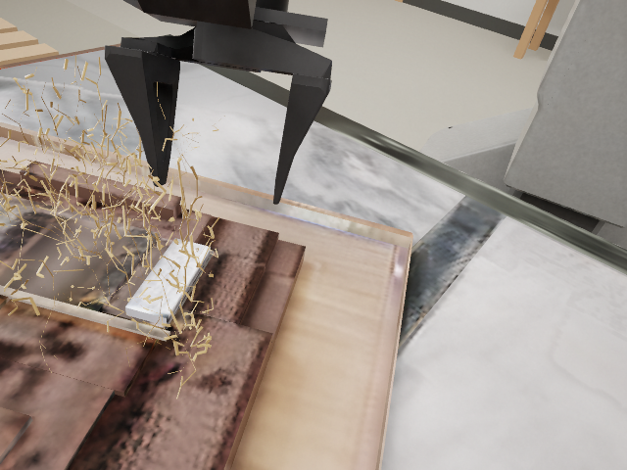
**Question:** Quick one: depth of the brown architectural model seen at <60, 357>?
**Answer:** around 26.8 centimetres

**Question:** How far does the camera sit from point <41, 242>?
**Answer:** around 33.6 centimetres

**Question:** How far into the scene is point <321, 448>, counting from the camera?
**Answer:** around 28.2 centimetres

